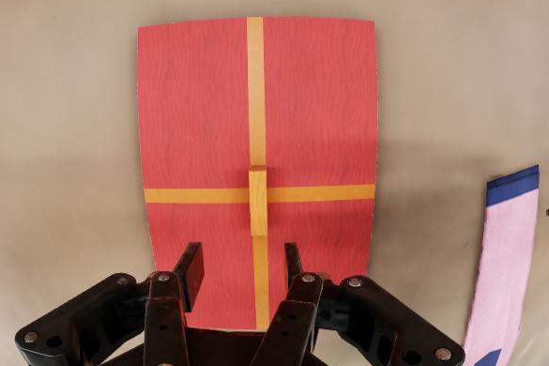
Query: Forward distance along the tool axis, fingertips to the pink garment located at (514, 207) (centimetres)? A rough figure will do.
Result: 12 centimetres
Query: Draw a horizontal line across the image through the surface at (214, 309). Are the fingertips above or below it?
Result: above
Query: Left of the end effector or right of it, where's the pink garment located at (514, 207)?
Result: right
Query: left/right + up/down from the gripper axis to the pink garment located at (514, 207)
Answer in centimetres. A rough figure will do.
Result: 34 centimetres to the right, 3 centimetres down
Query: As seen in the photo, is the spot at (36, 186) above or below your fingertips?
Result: above
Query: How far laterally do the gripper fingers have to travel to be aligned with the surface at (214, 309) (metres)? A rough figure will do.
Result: 0.04 metres to the left
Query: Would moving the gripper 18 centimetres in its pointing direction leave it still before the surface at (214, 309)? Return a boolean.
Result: false
